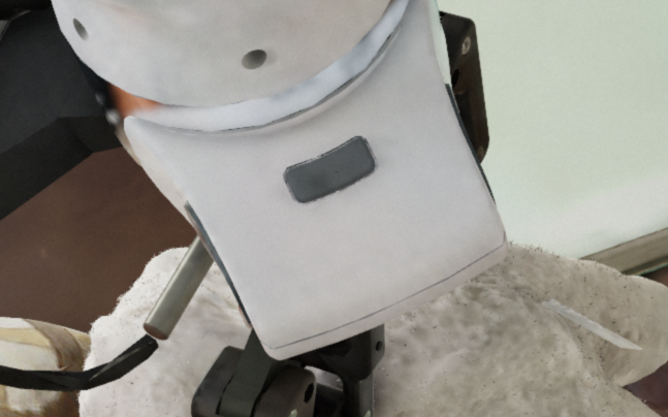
Quick one: depth of the point at (170, 275)? -> About 87.3 centimetres from the camera.
Please report the distance between the lens and the point at (544, 85). -> The camera is 126.4 centimetres from the point at (544, 85).
Find the depth of the point at (50, 146). -> It's roughly 72.8 centimetres from the lens.
